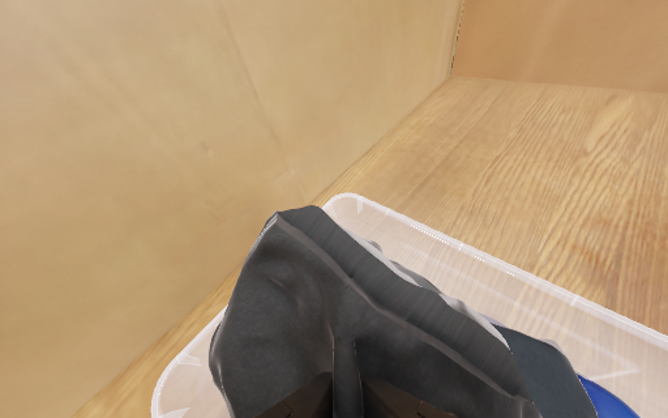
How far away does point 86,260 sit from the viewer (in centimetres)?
23.0

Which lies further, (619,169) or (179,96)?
(619,169)

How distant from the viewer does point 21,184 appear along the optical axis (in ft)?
0.58

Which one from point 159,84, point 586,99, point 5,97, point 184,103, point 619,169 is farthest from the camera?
point 586,99

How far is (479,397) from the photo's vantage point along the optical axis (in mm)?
71

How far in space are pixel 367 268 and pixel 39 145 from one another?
0.949ft

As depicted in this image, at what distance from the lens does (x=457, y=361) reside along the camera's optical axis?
77 mm

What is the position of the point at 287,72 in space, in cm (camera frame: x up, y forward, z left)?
(19.9, 30.0, 6.8)

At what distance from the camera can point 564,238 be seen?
0.31m

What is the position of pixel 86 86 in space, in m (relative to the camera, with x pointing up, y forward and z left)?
(0.106, 0.179, 0.216)

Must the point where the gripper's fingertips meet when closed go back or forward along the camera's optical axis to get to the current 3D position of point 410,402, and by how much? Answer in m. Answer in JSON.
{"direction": "back", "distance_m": 0.031}

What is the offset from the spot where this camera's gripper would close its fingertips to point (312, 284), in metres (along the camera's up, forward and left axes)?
(0.030, 0.025, 0.017)

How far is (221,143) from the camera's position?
27.7 centimetres

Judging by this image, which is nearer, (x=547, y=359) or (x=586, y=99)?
(x=547, y=359)

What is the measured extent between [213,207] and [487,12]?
813 mm

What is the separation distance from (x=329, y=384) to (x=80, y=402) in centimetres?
48.8

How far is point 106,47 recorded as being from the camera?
178 mm

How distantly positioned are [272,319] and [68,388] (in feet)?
1.29

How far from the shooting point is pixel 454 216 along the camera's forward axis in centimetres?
36.7

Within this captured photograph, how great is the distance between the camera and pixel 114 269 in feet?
0.83

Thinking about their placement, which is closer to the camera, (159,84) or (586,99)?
(159,84)

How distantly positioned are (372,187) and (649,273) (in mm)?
391

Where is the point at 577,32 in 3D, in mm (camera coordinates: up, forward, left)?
(402, 468, -554)

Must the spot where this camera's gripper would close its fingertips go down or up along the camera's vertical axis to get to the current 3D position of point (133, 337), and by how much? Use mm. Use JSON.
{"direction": "down", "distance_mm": 125}

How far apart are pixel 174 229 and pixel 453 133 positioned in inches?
23.65

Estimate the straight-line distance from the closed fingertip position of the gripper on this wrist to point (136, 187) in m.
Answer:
0.29

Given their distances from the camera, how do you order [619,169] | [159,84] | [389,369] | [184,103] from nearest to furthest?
[389,369], [159,84], [184,103], [619,169]
